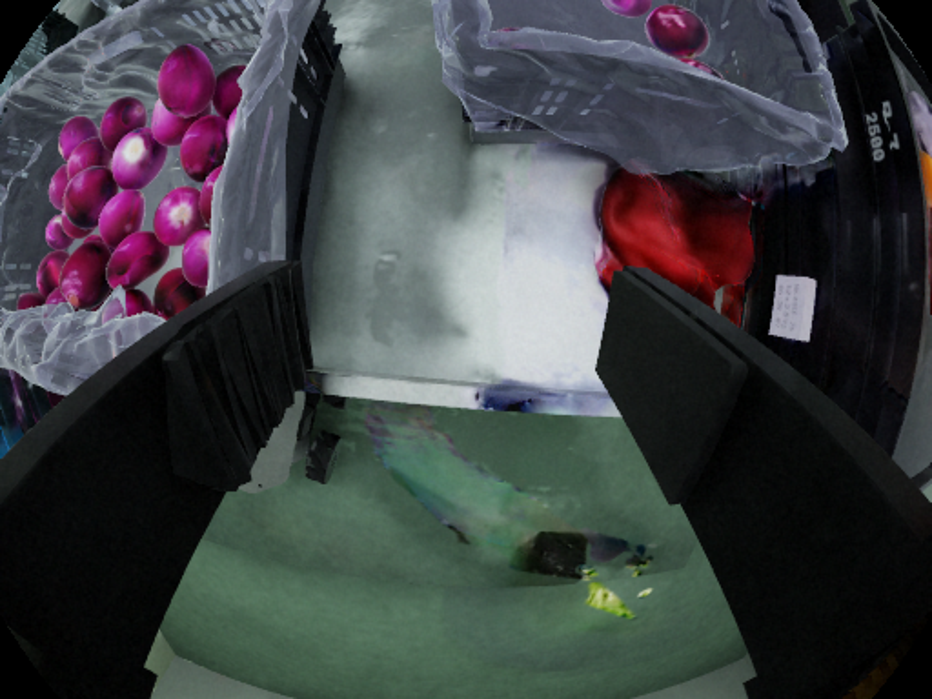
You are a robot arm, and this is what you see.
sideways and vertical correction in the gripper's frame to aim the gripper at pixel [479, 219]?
right by 2.3 cm, then down by 2.1 cm
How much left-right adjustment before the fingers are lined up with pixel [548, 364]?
right by 10.8 cm
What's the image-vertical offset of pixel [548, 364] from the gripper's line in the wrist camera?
down by 18.9 cm
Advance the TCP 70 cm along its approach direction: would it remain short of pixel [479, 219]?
no
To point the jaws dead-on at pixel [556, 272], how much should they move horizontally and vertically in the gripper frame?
right by 11.4 cm, then down by 8.1 cm
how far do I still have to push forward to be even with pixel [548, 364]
30.9 cm
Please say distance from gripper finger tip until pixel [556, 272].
36.8 cm
